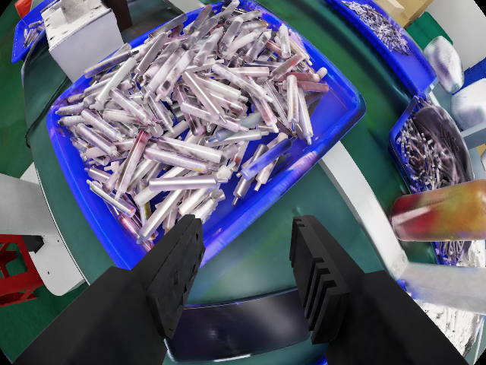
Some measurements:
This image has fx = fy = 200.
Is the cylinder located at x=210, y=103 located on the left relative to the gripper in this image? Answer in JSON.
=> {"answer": true}
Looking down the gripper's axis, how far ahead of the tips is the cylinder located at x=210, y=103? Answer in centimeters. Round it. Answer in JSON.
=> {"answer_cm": 11}
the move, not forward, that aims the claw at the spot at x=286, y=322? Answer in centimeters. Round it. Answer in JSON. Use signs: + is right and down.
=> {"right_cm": 4, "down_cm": 16}
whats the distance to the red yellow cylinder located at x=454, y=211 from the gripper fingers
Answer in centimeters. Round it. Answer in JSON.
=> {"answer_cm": 24}
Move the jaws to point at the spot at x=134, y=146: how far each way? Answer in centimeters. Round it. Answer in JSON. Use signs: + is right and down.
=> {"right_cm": -10, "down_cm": -3}
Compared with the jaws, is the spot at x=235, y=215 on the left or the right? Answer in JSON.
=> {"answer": "left"}
